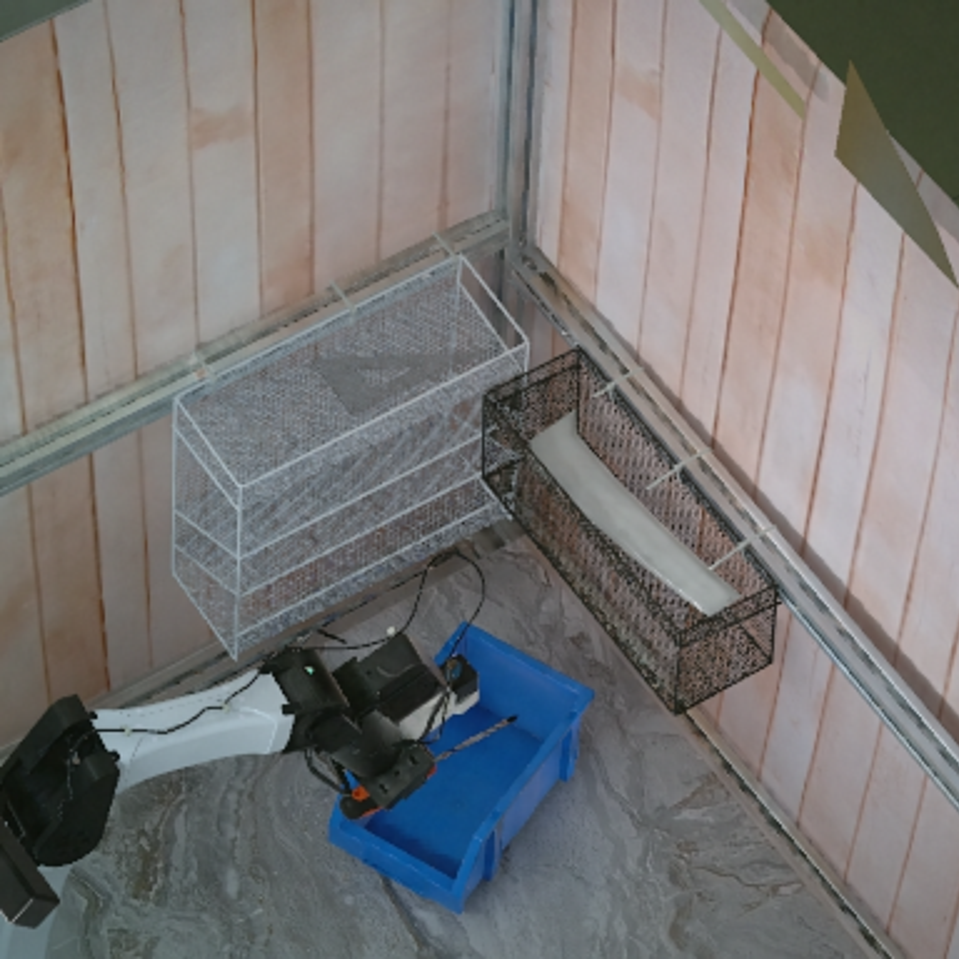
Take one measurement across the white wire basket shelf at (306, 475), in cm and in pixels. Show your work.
True size ≈ 39.8 cm
Endpoints: (172, 545), (529, 360)
Size in pixels = sqrt((529 - 172)^2 + (545 - 360)^2) = 402 px
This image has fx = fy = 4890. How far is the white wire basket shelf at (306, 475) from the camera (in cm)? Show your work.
Depth = focal length * true size / size in pixels = 4890 * 39.8 / 402 = 484.1 cm
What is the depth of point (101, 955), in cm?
463.5
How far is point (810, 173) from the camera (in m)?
4.15
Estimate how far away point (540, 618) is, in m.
4.88
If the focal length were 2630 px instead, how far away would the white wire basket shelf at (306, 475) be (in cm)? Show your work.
Depth = focal length * true size / size in pixels = 2630 * 39.8 / 402 = 260.4 cm
